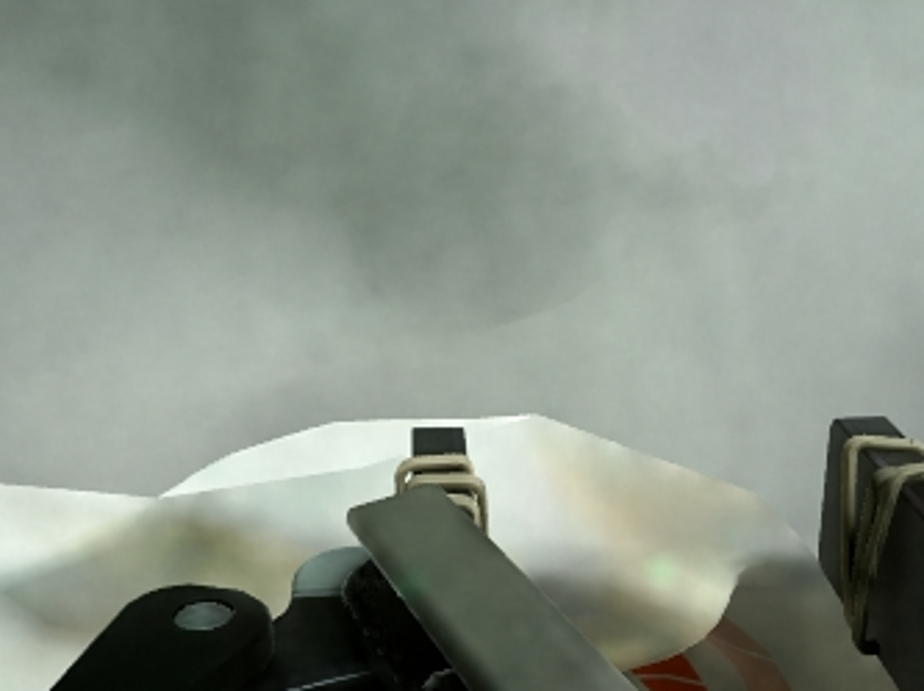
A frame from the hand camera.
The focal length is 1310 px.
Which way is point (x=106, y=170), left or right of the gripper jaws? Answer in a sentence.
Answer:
I'd say left.
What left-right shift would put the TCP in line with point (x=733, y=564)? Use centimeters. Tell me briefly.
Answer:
4.8 cm to the right.
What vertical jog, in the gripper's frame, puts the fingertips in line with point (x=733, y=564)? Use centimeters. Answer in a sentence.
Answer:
Offset is 7.7 cm down.
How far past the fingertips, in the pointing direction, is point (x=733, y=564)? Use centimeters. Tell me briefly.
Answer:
Something like 11.8 cm.
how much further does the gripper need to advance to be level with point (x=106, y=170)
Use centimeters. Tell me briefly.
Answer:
About 17.9 cm along the axis.
